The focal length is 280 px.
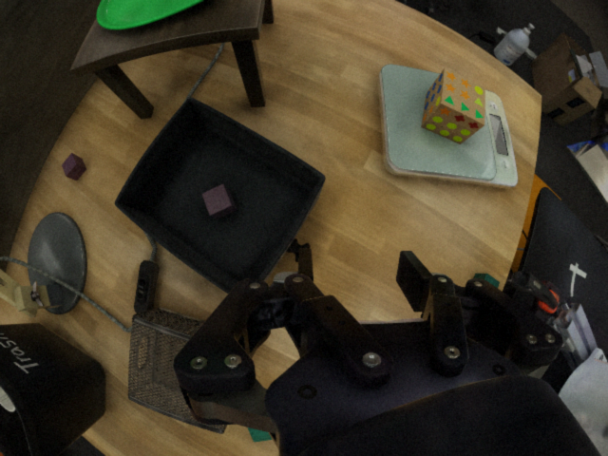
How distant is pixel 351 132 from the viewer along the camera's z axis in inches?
12.39

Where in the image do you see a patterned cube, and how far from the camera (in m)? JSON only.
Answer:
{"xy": [455, 100], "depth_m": 0.236}

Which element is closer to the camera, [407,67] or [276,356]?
[276,356]

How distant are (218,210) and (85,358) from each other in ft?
0.897

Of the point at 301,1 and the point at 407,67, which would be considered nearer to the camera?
the point at 407,67

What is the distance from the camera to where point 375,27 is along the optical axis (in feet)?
1.120

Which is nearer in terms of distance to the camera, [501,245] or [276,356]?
[276,356]

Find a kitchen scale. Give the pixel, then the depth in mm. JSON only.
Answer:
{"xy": [484, 167], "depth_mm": 285}

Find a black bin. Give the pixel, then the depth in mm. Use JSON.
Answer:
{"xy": [171, 178], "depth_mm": 292}

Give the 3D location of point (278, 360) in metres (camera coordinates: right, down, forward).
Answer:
(-0.028, 0.146, 0.279)

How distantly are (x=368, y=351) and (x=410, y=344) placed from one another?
0.022m

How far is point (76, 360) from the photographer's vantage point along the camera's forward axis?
233 millimetres

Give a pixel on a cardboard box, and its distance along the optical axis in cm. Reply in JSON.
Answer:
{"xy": [564, 66], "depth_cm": 85.8}

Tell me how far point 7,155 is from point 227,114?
356mm

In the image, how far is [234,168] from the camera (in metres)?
0.295

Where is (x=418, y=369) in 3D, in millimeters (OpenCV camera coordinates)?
(34, 42, 70)

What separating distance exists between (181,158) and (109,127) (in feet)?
0.512

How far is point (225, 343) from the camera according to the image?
0.077m

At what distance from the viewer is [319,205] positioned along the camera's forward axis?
0.992ft

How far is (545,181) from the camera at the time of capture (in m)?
1.079

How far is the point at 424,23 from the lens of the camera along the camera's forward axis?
0.347m

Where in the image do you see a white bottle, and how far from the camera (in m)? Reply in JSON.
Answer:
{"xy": [517, 47], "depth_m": 0.993}
